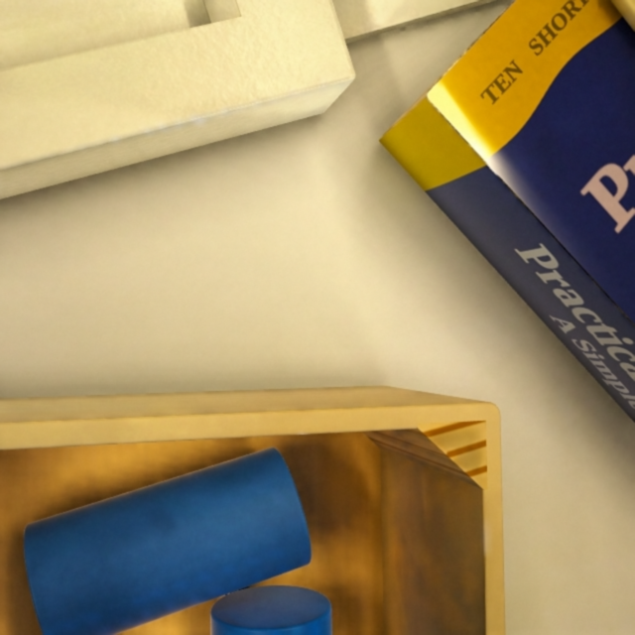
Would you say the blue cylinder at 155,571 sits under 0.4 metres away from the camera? Yes.
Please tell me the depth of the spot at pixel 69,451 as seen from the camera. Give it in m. 0.182 metres.
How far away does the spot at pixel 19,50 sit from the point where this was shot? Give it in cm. 17.5 centimetres.
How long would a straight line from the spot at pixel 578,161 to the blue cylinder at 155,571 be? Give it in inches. 5.4 inches.
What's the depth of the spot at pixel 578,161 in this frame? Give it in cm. 17.9 centimetres.
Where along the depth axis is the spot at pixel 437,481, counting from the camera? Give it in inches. 6.6 inches.
